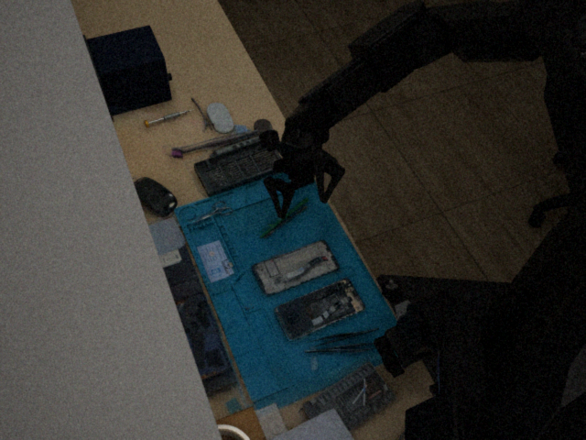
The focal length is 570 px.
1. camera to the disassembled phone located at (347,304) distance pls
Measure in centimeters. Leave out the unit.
107.3
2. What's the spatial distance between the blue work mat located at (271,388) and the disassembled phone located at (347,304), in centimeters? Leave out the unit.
21.2
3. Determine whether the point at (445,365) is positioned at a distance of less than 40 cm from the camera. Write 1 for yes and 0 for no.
0
